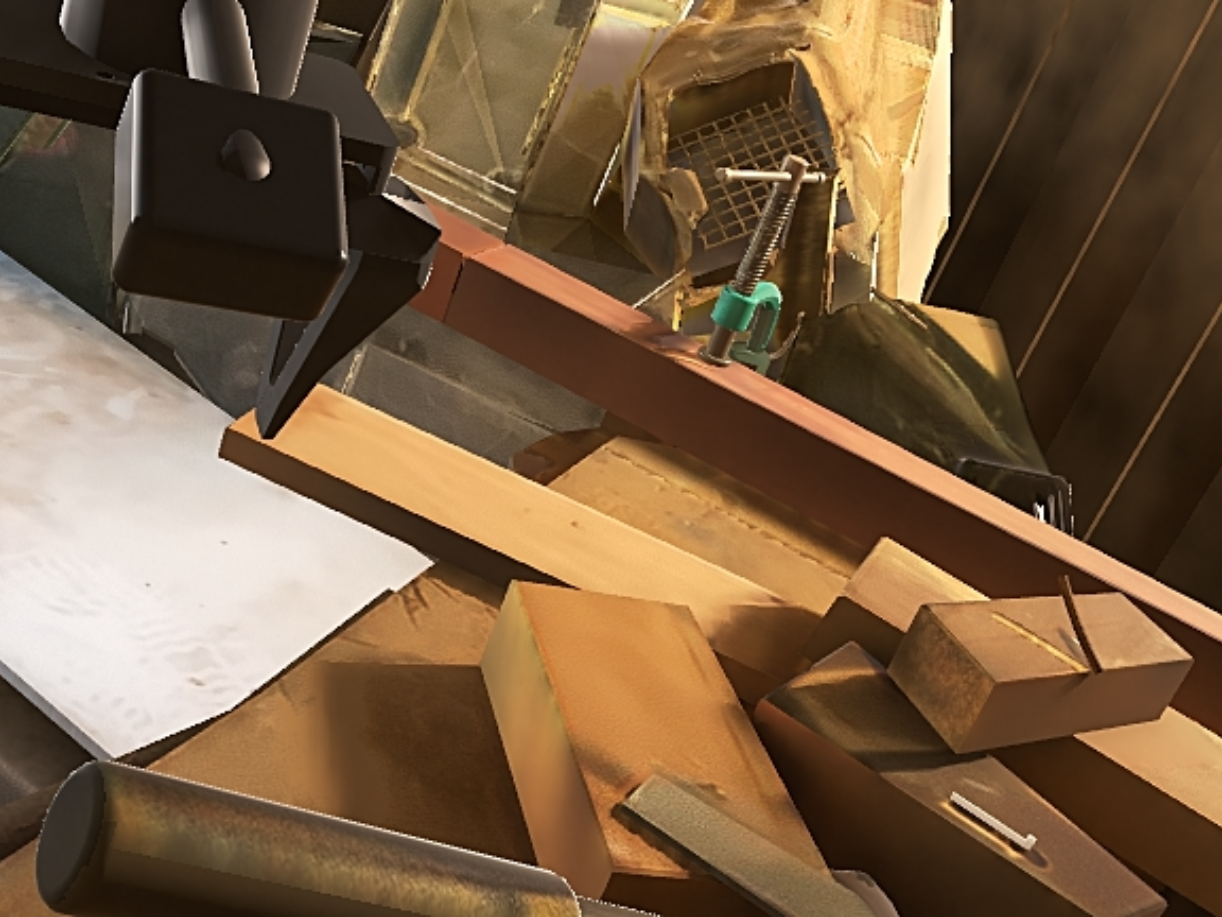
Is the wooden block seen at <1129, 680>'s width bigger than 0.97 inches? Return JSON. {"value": true}
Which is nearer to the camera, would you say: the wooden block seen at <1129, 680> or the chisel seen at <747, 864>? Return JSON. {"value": "chisel"}
